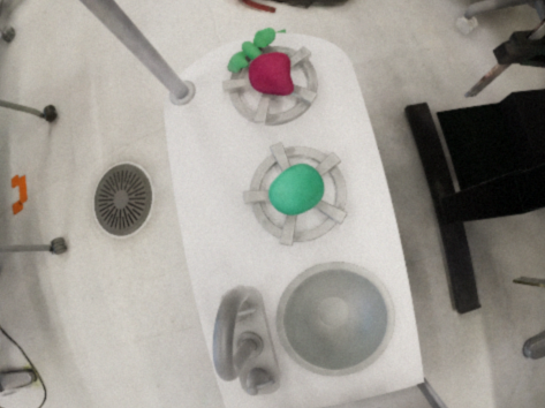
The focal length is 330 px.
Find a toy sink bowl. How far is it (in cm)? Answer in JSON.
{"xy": [312, 315], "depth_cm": 50.0}
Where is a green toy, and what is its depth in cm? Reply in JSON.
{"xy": [297, 184], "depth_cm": 37.3}
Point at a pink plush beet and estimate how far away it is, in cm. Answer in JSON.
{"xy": [265, 80], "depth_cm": 40.2}
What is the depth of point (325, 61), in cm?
45.4
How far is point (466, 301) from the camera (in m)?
0.830
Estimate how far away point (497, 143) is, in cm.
82.6
